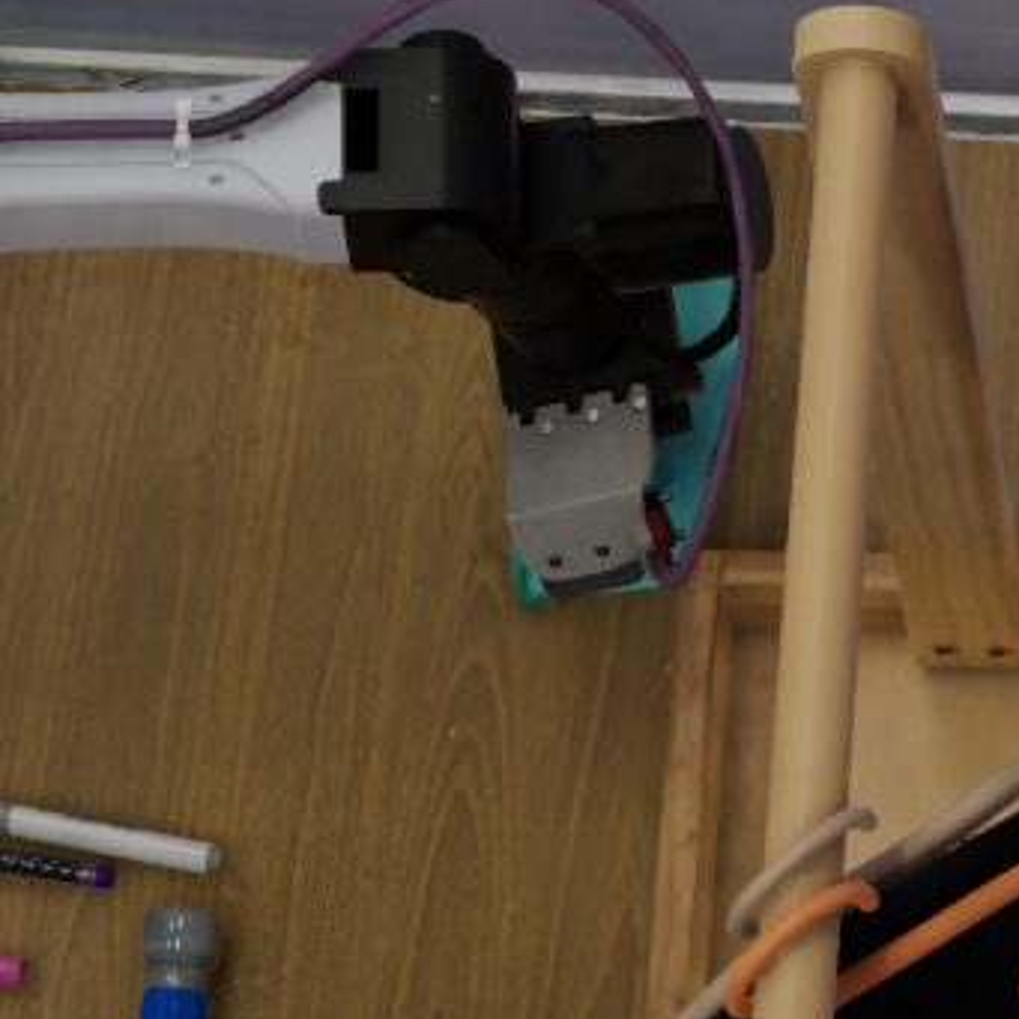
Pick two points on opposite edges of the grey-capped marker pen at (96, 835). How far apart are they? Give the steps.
Actual size ≈ 9.4 cm
Edges: (9, 818), (226, 862)
Apparent size = √((226 - 9)² + (862 - 818)²) = 221 px
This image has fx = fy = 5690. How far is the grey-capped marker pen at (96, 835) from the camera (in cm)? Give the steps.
Depth = focal length × actual size / apparent size = 5690 × 9.4 / 221 = 242.0 cm
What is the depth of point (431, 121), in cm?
210.1
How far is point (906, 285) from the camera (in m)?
2.01
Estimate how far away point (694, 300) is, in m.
2.43
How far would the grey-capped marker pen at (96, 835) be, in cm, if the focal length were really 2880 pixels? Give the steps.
Depth = focal length × actual size / apparent size = 2880 × 9.4 / 221 = 122.5 cm
